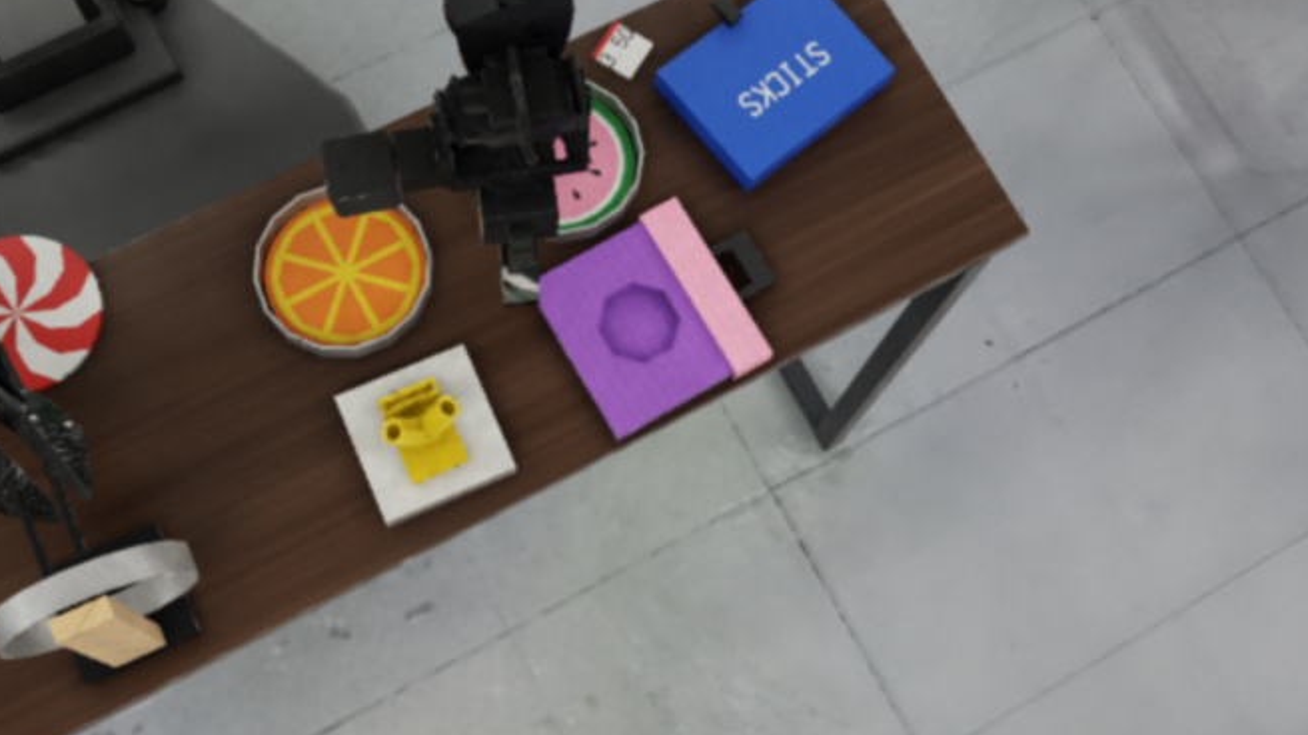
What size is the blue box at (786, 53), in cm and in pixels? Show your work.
True size ≈ 17.1 cm
Endpoints: (695, 134), (839, 8)
Apparent size = sqrt((839 - 695)^2 + (134 - 8)^2) = 191 px
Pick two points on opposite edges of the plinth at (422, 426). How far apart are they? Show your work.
True size ≈ 11.4 cm
Endpoints: (398, 369), (452, 499)
Apparent size = sqrt((452 - 398)^2 + (499 - 369)^2) = 141 px
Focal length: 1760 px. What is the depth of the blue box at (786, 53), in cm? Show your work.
Depth = focal length * true size / apparent size = 1760 * 17.1 / 191 = 157.6 cm
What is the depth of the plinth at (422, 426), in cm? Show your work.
Depth = focal length * true size / apparent size = 1760 * 11.4 / 141 = 142.3 cm
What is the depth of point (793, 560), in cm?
231.7
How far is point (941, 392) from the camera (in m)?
2.408
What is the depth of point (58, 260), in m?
1.428
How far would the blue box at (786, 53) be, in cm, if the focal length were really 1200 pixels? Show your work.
Depth = focal length * true size / apparent size = 1200 * 17.1 / 191 = 107.4 cm
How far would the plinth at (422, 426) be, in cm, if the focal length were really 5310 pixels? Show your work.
Depth = focal length * true size / apparent size = 5310 * 11.4 / 141 = 429.3 cm
